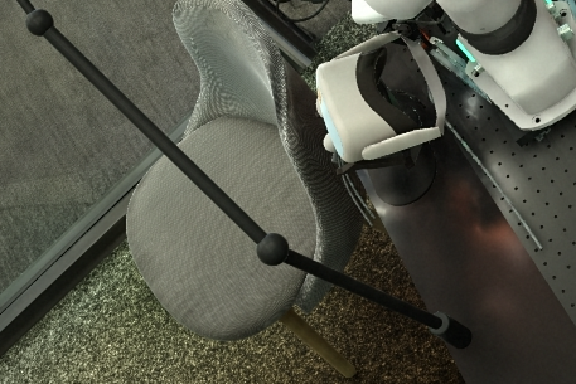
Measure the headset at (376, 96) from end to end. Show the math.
Real size: about 18.1 cm
Opposite edges: (322, 115), (438, 76)
Size in the image = sqrt((438 - 322)^2 + (115 - 76)^2) = 122 px
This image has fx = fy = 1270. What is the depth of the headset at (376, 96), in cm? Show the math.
Distance from the camera = focal length * real size / size in the image = 1270 * 18.1 / 122 = 188.4 cm
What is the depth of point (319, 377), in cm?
286.1
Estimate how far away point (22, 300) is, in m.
3.232
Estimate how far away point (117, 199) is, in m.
3.217
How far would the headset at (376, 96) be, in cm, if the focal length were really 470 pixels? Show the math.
Distance from the camera = focal length * real size / size in the image = 470 * 18.1 / 122 = 69.7 cm
